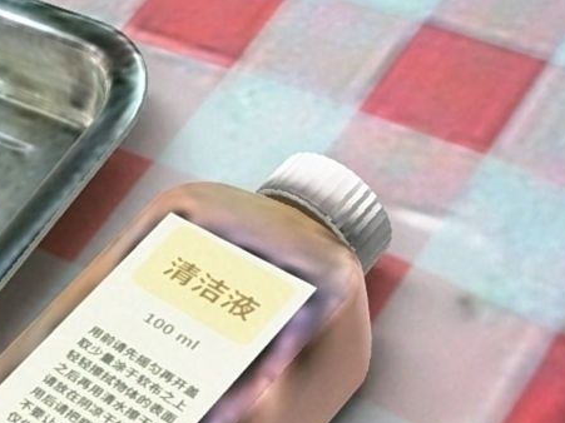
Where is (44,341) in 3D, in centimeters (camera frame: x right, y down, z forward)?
(-5.4, 3.0, 35.1)

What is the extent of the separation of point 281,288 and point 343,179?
0.125ft

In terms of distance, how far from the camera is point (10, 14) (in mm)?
448

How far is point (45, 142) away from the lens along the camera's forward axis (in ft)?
1.460

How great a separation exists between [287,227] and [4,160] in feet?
0.368

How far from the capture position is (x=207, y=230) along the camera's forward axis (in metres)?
0.366

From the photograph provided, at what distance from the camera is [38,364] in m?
0.346

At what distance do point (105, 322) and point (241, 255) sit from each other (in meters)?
0.035

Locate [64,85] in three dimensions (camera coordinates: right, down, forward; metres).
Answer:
(-0.063, -0.037, 0.446)

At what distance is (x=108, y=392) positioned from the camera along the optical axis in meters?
0.339

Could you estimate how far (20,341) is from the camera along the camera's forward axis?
1.154 ft

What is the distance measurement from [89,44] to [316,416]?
5.32 inches

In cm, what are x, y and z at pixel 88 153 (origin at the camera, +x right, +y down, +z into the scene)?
(-5.1, -1.6, 40.8)

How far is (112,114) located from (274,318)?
0.096 metres

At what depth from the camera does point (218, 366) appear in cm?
34.0

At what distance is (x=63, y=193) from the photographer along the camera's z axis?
0.400 meters

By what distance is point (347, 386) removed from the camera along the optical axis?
1.214ft
